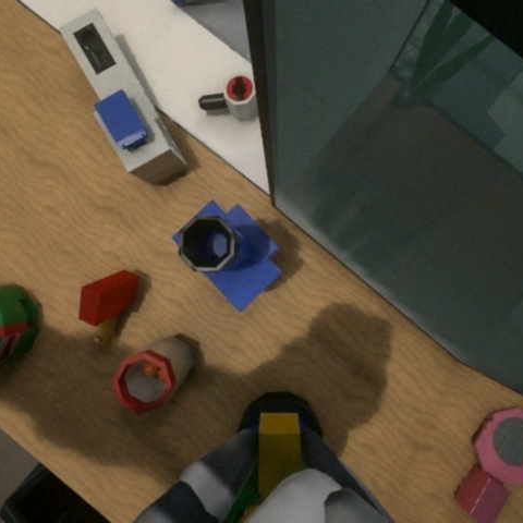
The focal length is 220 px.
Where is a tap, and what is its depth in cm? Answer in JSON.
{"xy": [96, 308], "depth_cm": 14.1}
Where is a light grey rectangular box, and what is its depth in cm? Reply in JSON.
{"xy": [162, 157], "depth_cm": 15.0}
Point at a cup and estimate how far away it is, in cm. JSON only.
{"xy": [179, 361], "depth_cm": 15.7}
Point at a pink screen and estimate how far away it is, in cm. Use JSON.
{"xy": [484, 493], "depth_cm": 15.7}
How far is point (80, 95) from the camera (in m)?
0.184
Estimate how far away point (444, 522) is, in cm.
17.0
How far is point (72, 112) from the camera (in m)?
0.183
